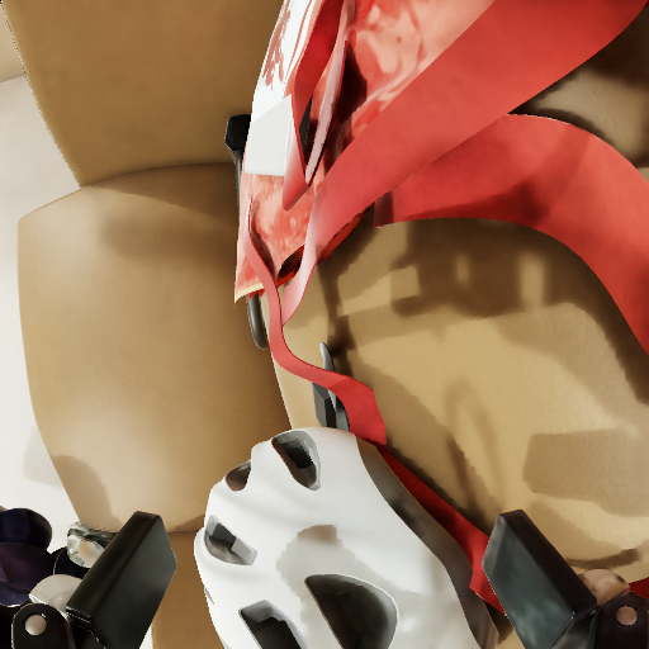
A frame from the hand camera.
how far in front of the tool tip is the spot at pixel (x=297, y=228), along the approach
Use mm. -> The spot at pixel (x=297, y=228): 64 mm.
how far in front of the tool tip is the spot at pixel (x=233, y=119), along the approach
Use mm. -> The spot at pixel (x=233, y=119): 280 mm.
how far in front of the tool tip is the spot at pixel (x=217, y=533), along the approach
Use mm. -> The spot at pixel (x=217, y=533): 57 mm.
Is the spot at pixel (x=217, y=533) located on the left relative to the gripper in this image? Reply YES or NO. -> YES
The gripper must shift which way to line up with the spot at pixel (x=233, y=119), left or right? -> Left, I think.
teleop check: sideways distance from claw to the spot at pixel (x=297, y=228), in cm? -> That's 1.3 cm to the left.
